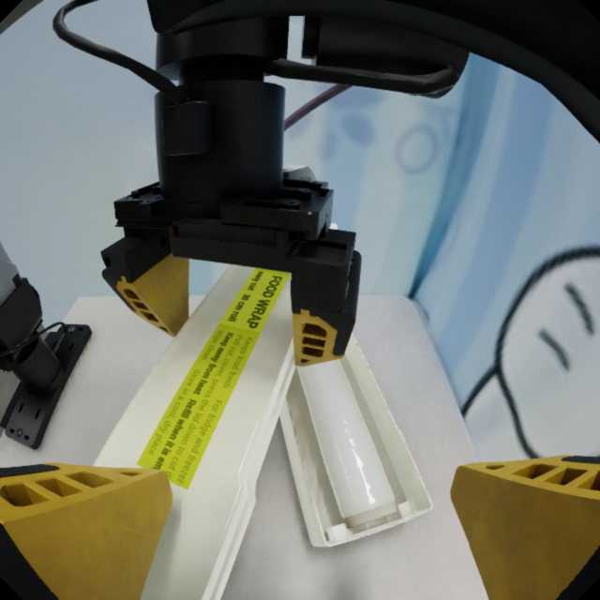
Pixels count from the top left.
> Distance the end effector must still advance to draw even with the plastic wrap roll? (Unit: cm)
11.7
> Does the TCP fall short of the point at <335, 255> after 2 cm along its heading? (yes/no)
yes
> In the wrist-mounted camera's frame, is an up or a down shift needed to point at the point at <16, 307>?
up
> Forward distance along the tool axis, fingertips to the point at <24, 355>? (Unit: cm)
13.7
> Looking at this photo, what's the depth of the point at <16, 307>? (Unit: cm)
17.8
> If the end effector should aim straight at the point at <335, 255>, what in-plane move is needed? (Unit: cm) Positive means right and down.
[0.9, -7.5]
